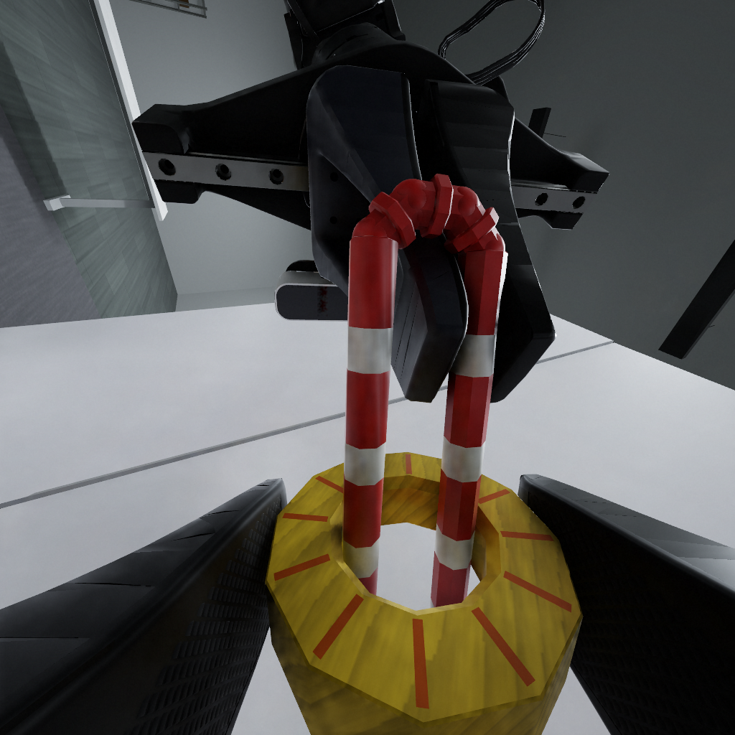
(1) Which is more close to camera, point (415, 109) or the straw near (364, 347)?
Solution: The straw near (364, 347).
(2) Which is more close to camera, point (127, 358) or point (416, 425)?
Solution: Point (416, 425).
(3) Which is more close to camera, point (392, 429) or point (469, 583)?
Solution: Point (469, 583).
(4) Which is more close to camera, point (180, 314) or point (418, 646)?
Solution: Point (418, 646).
